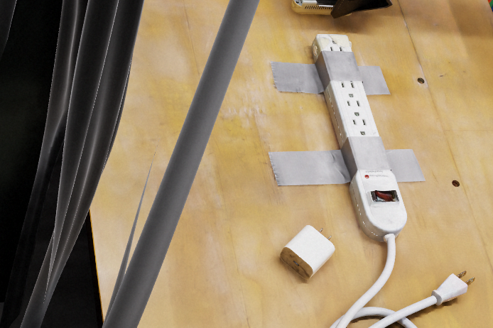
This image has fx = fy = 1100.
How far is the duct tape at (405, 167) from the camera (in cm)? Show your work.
True size ≈ 5.1 cm
Edge pixels: (346, 139), (347, 182)
Size in pixels = √((347 - 346)² + (182 - 139)²) = 43 px
Depth = focal length × true size / size in pixels = 1100 × 5.1 / 43 = 130.5 cm
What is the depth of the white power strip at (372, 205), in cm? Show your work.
True size ≈ 5.5 cm
Edge pixels: (355, 211), (401, 197)
Size in pixels = √((401 - 355)² + (211 - 197)²) = 48 px
Depth = focal length × true size / size in pixels = 1100 × 5.5 / 48 = 126.0 cm
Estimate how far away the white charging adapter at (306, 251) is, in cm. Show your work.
True size ≈ 4.9 cm
Edge pixels: (291, 268), (322, 235)
Size in pixels = √((322 - 291)² + (268 - 235)²) = 45 px
Depth = focal length × true size / size in pixels = 1100 × 4.9 / 45 = 119.8 cm
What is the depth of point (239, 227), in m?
1.21
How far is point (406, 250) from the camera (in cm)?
125.2
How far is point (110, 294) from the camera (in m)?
1.12
